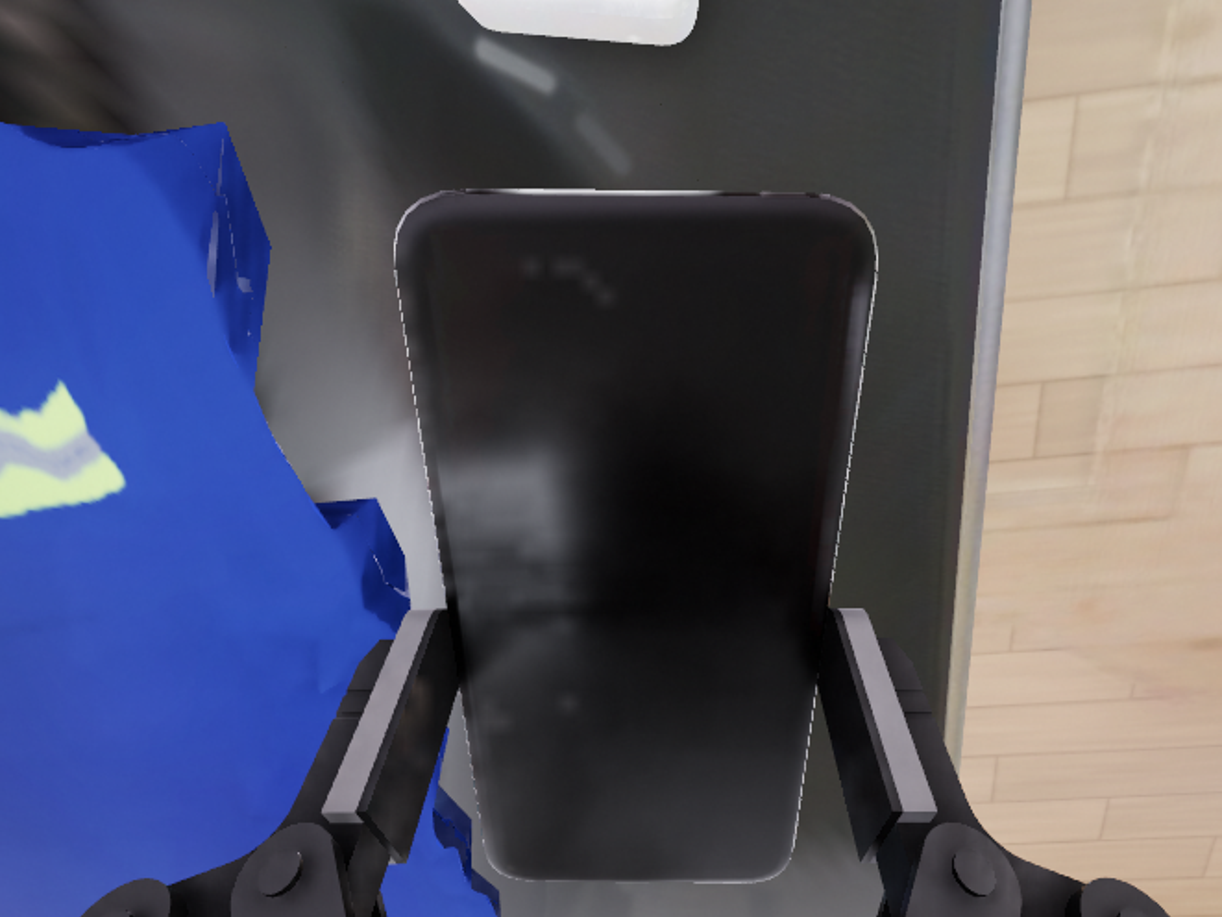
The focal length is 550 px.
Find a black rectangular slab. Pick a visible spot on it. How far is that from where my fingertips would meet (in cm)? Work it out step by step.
Where the fingertips would meet: pixel (638, 621), depth ≈ 11.9 cm
Black rectangular slab: pixel (570, 341), depth ≈ 9.0 cm
Forward = object depth − fingertip depth = 9.0 − 11.9 = -2.9 cm
Right of the fingertips ≈ -1.0 cm
Down from the fingertips ≈ -5.6 cm
Total distance = √(forward² + right² + down²) = √((-2.9)² + (-1.0)² + (-5.6)²) = 6.4 cm
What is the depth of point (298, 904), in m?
0.07
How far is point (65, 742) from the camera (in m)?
0.28
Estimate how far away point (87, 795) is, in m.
0.29
